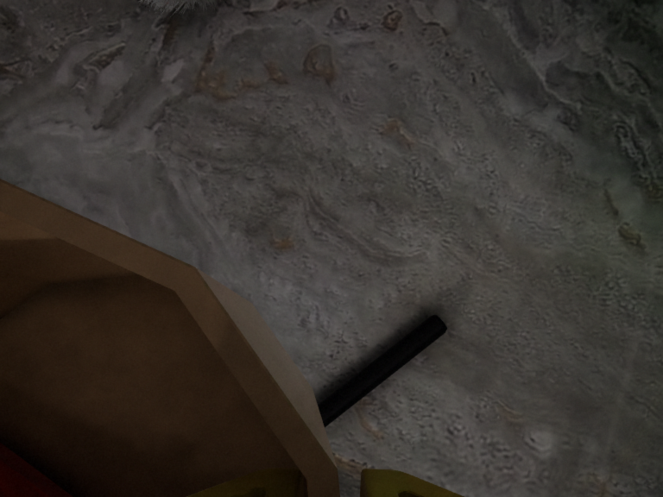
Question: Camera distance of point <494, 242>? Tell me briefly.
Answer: Looks like 0.248 m.

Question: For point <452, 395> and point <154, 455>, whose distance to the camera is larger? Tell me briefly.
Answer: Point <452, 395> sits farther back.

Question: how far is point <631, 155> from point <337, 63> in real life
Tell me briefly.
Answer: About 0.120 m, straight-line.

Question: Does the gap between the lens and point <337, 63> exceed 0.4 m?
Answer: no

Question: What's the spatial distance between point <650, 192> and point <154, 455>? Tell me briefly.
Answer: Approximately 0.201 m.

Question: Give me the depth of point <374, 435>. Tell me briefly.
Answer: Around 0.240 m.

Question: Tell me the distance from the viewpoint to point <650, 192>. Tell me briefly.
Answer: Somewhere near 0.247 m.

